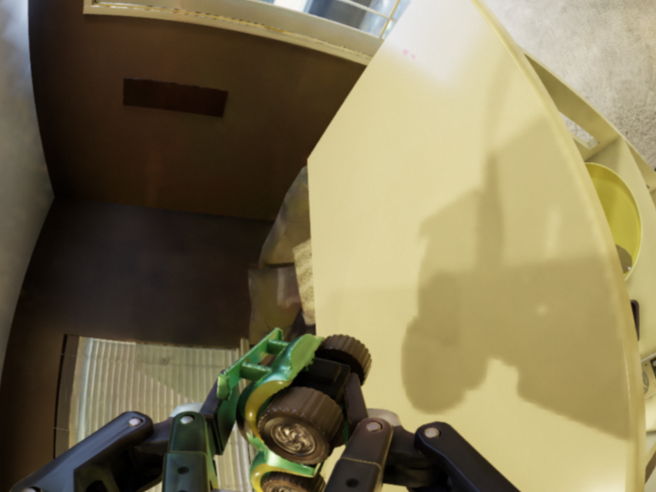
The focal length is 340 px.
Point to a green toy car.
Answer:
[312,386]

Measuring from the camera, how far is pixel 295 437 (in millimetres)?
102

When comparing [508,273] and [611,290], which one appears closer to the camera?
[611,290]

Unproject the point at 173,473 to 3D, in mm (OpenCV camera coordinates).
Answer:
(-39, 59, 67)

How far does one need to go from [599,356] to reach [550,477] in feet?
0.168

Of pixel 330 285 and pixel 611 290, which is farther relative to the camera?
pixel 330 285

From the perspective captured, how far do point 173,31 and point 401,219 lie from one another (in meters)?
1.929

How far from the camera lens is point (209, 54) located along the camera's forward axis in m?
1.636

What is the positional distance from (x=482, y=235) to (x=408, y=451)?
0.317 ft

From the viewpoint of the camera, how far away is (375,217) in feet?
0.760

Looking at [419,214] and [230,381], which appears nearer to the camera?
[230,381]

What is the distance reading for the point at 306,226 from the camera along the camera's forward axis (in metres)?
2.054

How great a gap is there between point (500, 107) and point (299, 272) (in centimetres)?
186.4

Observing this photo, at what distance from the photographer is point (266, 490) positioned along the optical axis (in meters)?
0.113

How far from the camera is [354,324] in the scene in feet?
0.803

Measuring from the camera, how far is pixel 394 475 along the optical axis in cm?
9.3

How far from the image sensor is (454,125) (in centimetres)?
16.2

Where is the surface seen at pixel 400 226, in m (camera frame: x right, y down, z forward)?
(0.044, -0.012, 0.203)
